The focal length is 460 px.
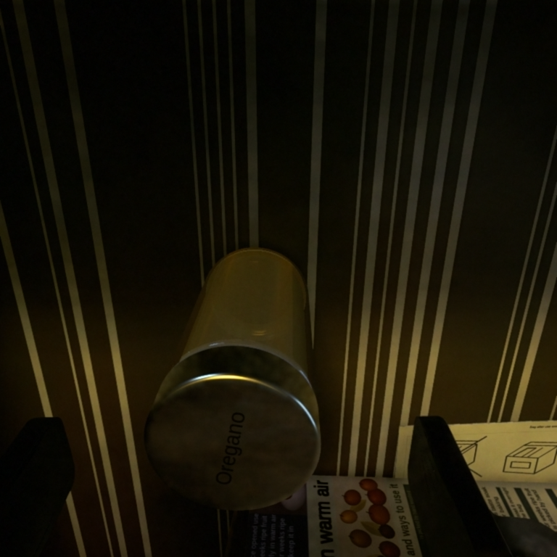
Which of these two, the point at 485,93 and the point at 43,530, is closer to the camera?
the point at 43,530

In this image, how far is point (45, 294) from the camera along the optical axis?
7.96 inches

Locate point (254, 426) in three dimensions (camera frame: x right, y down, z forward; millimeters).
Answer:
(-6, 35, 111)

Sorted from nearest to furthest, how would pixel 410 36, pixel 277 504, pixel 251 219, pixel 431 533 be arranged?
pixel 431 533 < pixel 410 36 < pixel 251 219 < pixel 277 504

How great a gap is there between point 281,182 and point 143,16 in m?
0.074

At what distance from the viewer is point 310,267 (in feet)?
0.636

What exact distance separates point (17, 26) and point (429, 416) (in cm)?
18.1

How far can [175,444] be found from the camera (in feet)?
0.376

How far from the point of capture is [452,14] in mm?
156

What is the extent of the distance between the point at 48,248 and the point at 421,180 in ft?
0.505

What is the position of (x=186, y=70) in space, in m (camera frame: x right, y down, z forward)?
(-0.033, -0.074, 0.165)

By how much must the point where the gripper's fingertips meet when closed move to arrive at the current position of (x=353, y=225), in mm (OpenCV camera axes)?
(40, -57, 58)

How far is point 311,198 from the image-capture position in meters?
0.182

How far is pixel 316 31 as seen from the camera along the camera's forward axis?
159mm

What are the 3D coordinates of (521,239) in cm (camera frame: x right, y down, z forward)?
(9.8, -1.6, 18.7)

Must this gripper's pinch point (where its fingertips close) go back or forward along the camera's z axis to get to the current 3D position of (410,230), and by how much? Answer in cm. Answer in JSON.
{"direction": "forward", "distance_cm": 5.8}

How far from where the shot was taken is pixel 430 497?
10.0 centimetres

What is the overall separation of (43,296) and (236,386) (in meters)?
0.134

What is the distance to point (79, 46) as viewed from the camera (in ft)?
0.532

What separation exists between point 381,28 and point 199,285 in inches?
4.68

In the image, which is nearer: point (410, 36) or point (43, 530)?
point (43, 530)

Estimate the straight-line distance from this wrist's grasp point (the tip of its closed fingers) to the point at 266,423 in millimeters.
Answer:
19

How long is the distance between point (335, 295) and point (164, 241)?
7.5 centimetres

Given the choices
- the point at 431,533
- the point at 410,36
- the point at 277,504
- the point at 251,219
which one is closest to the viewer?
the point at 431,533

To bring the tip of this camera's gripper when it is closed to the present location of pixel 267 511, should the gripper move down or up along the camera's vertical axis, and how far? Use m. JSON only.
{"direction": "down", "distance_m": 0.074}

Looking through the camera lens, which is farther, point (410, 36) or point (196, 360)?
point (410, 36)

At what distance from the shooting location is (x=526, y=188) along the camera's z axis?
0.178 metres
